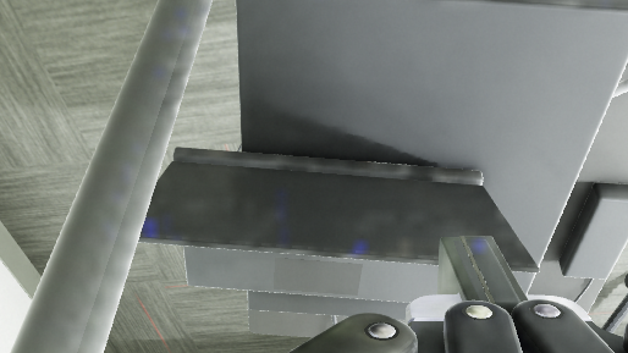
> How wide is the power brick where the fingers would close on it?
6.9 cm
